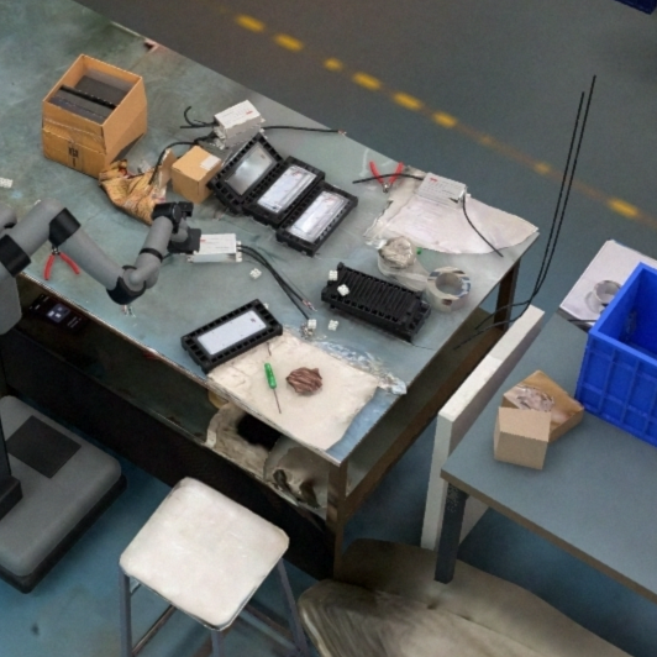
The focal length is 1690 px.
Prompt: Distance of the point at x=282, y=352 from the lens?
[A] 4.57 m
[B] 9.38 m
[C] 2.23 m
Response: [A]

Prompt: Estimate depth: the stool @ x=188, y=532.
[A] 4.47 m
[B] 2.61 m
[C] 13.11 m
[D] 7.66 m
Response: [A]

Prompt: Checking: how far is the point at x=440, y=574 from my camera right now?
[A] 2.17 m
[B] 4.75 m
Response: [B]

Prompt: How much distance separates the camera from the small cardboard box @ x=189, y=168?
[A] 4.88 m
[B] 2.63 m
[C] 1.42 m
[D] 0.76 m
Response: [A]

